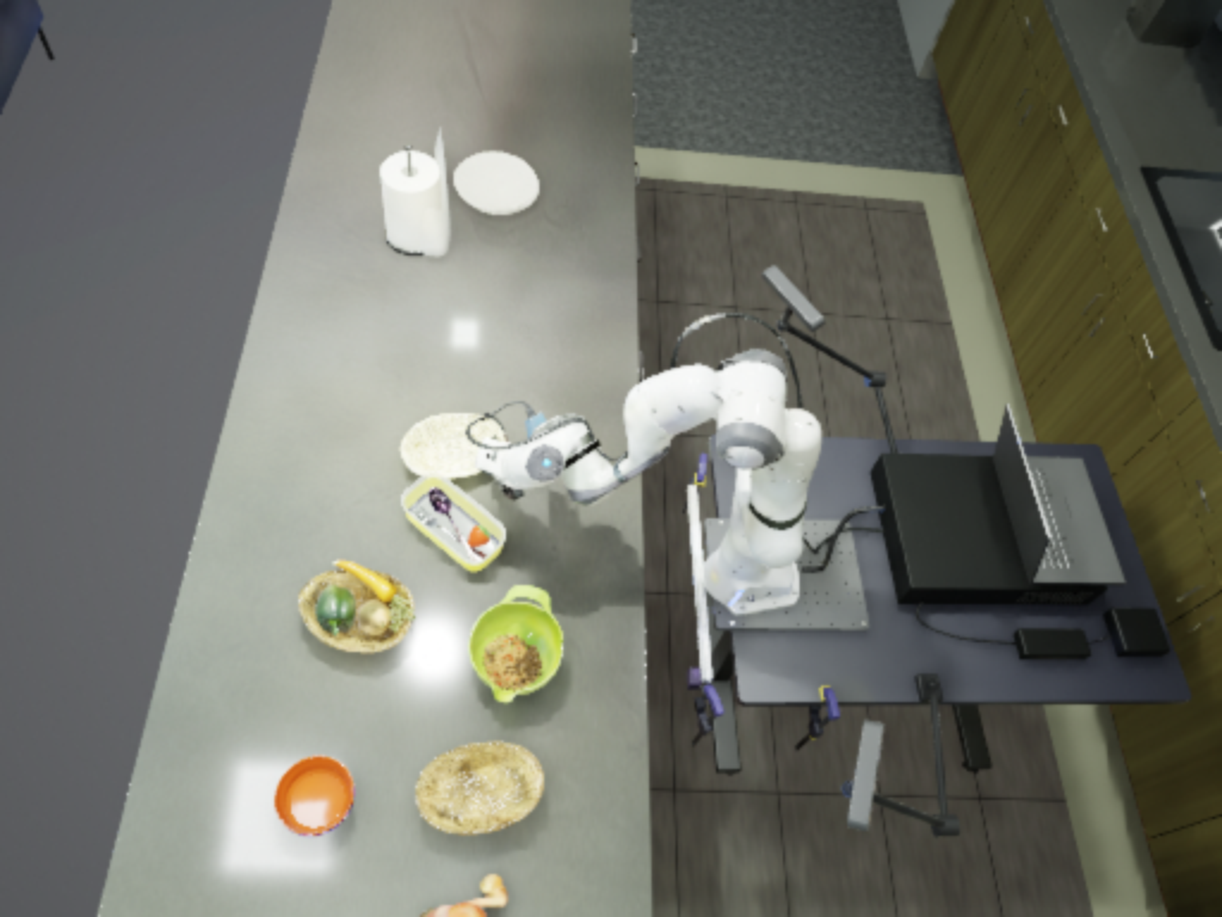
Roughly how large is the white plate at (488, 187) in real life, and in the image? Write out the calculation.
Actual span ≈ 22.9 cm
Opposite edges: (453, 181), (537, 181)
Span in the image = 537 − 453 = 84 px
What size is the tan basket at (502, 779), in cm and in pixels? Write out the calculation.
Actual span ≈ 23.5 cm
Opposite edges: (415, 789), (543, 789)
Span in the image = 543 − 415 = 128 px
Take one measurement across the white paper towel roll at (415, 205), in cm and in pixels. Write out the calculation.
Actual span ≈ 26.9 cm
Opposite edges: (411, 146), (419, 255)
Span in the image = √((419 − 411)² + (255 − 146)²) = 109 px
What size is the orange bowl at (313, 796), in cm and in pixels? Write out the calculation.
Actual span ≈ 13.5 cm
Opposite edges: (287, 769), (340, 821)
Span in the image = √((340 − 287)² + (821 − 769)²) = 74 px
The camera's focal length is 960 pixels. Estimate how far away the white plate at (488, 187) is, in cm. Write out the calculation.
Distance from the camera = focal length × actual span / span in the image = 960 × 22.9 / 84 = 261.7 cm
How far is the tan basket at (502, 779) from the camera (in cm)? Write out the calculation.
Distance from the camera = focal length × actual span / span in the image = 960 × 23.5 / 128 = 176.2 cm
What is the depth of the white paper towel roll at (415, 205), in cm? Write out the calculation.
Distance from the camera = focal length × actual span / span in the image = 960 × 26.9 / 109 = 236.9 cm
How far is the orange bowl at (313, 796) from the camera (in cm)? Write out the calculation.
Distance from the camera = focal length × actual span / span in the image = 960 × 13.5 / 74 = 175.1 cm
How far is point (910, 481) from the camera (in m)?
2.308
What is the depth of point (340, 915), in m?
1.696
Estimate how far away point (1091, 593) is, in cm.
221.7
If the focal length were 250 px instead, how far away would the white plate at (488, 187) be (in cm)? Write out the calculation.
Distance from the camera = focal length × actual span / span in the image = 250 × 22.9 / 84 = 68.2 cm
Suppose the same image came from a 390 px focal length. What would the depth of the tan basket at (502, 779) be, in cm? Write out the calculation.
Distance from the camera = focal length × actual span / span in the image = 390 × 23.5 / 128 = 71.6 cm
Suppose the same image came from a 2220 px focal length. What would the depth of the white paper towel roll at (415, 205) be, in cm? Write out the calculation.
Distance from the camera = focal length × actual span / span in the image = 2220 × 26.9 / 109 = 547.9 cm
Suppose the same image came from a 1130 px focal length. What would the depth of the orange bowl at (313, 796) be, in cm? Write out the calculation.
Distance from the camera = focal length × actual span / span in the image = 1130 × 13.5 / 74 = 206.1 cm
